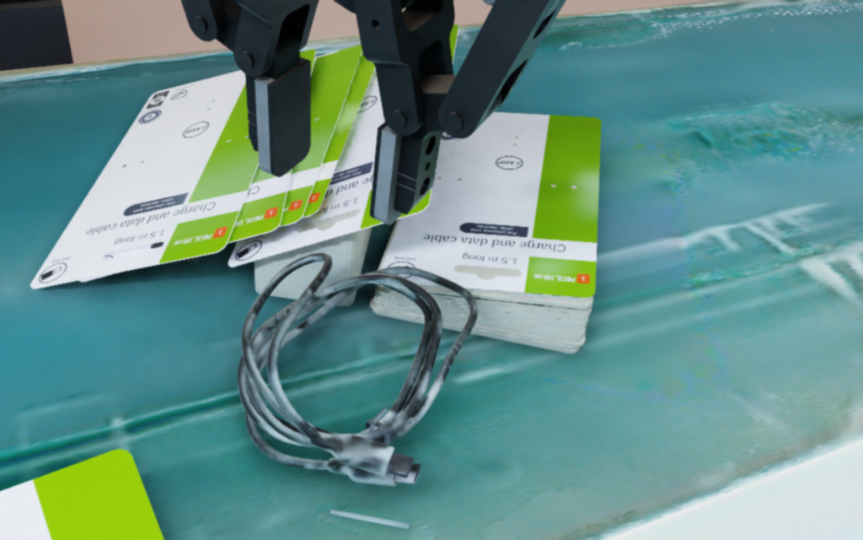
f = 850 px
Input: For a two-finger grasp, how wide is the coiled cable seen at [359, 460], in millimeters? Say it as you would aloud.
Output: Seventy-eight millimetres
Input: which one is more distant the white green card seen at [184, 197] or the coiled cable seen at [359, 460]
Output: The white green card
